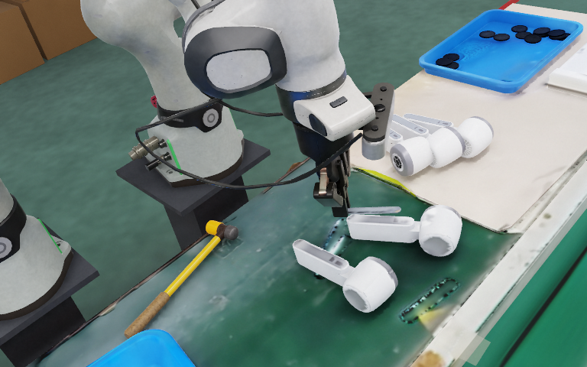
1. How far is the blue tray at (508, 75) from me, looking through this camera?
1.190 metres
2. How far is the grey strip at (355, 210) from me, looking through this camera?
0.818 metres
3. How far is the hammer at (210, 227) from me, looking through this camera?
0.936 metres
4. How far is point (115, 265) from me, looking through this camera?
2.068 metres
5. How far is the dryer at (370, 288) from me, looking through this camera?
0.737 metres
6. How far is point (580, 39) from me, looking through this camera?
1.267 metres
